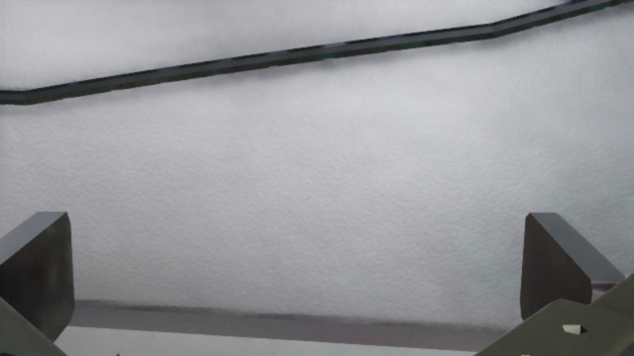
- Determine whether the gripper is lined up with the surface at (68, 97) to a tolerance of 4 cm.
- Nope.
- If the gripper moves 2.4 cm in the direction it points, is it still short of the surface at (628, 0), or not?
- Yep.
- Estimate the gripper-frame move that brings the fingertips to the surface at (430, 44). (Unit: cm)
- Right: 3.6 cm, up: 3.7 cm and forward: 6.2 cm.
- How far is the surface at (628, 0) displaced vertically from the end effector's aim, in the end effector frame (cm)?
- Up: 4.9 cm.
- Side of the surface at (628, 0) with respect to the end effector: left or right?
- Right.
